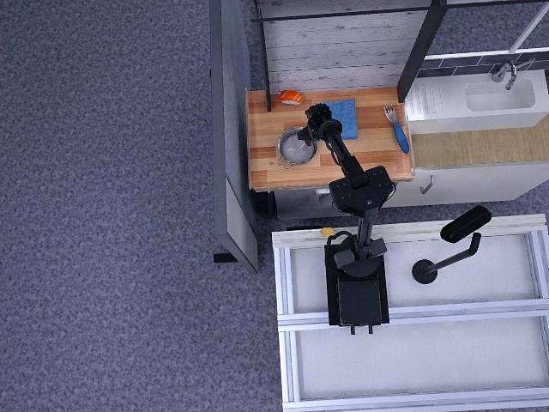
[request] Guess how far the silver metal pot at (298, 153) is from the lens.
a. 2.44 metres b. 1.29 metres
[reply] b
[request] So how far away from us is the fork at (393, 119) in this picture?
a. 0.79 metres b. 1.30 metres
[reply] b
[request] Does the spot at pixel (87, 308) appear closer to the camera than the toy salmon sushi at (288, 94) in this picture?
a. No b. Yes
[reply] a
